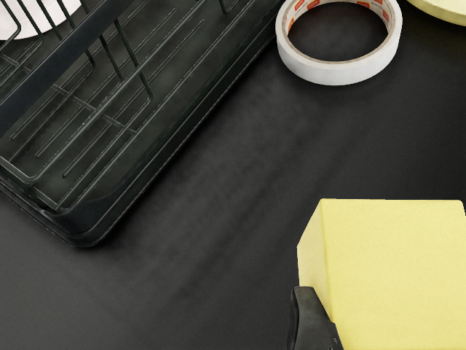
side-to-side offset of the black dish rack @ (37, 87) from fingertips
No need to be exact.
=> 12 centimeters to the left
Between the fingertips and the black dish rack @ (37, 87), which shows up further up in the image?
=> the black dish rack @ (37, 87)
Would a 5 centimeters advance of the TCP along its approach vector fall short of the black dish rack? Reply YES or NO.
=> YES
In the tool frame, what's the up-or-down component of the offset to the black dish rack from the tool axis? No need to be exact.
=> 4 centimeters up
